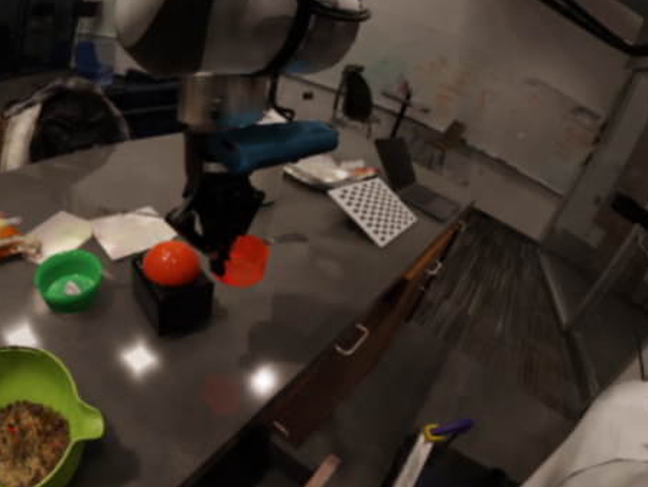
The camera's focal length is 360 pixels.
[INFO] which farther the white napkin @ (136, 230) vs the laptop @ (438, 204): laptop
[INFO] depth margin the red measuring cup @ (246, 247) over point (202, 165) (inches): 5.9
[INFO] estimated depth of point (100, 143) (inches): 39.1
